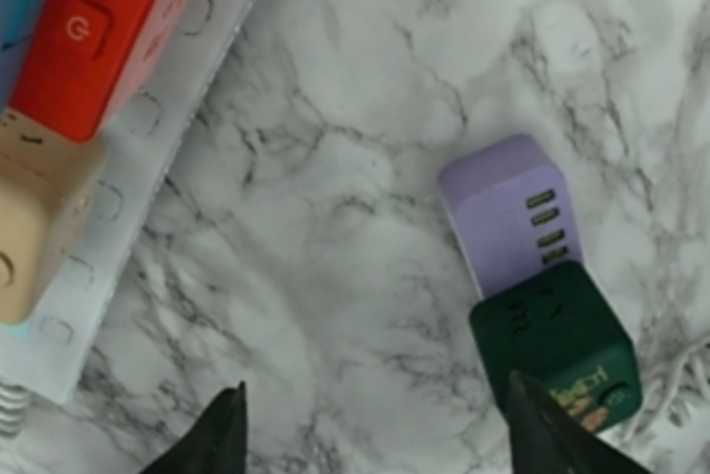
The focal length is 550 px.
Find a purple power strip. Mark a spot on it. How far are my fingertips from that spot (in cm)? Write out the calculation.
Where the fingertips would meet: at (378, 429), depth ≈ 15.2 cm
Purple power strip: at (514, 230), depth ≈ 21.9 cm
Ahead = object depth - fingertip depth = 21.9 - 15.2 = 6.7 cm
Right of the fingertips ≈ 6.0 cm
Down from the fingertips ≈ -5.2 cm
Straight-line distance = sqrt(ahead^2 + right^2 + down^2) = sqrt(6.7^2 + 6.0^2 + (-5.2)^2) = 10.4 cm
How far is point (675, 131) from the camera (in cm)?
23.8
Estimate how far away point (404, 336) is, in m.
0.282
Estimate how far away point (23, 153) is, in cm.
15.3
